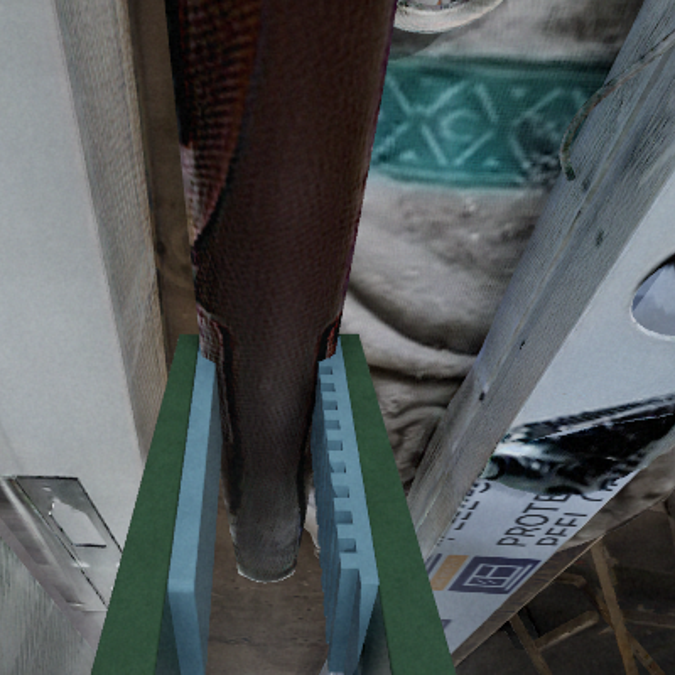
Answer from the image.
tool tip to the gray rectangular plate at (73, 584) (millimetres):
251
the gray metal lock faceplate L-R distance from jaws (millimetres; use signs: + is left):
73
the gray metal lock faceplate forward separation from the fingertips along the gripper's axis (millimetres):
85
